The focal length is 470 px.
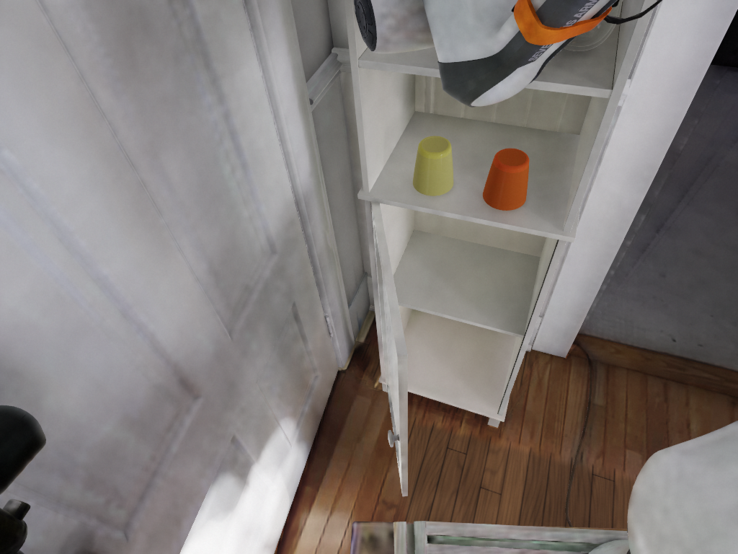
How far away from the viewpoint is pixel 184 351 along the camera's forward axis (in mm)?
705

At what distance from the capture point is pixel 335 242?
1.25m

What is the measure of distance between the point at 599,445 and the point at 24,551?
4.507ft

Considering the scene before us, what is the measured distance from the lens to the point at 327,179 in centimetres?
114.1

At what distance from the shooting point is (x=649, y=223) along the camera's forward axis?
1.92 m

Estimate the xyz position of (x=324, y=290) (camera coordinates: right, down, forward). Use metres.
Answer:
(-0.118, 0.036, 1.261)

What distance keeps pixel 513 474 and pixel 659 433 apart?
459 millimetres

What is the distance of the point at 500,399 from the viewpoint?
1.40m

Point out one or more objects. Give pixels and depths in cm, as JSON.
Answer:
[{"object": "yellow plastic cup", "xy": [431, 178], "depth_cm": 84.0}, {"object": "white cabinet door", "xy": [395, 327], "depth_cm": 70.7}, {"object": "orange plastic cup", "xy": [509, 168], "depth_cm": 77.3}]

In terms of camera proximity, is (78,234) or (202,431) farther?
(202,431)

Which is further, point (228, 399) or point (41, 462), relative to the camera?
point (228, 399)

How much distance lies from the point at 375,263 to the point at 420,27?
0.59 metres

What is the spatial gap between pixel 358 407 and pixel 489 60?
1247 mm

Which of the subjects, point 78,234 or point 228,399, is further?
point 228,399

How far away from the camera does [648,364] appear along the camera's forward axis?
4.999 ft

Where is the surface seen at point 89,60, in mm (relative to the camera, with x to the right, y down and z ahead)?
(-282, -217, 476)

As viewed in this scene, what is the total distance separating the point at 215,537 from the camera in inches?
35.88

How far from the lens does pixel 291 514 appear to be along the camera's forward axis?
4.268 feet
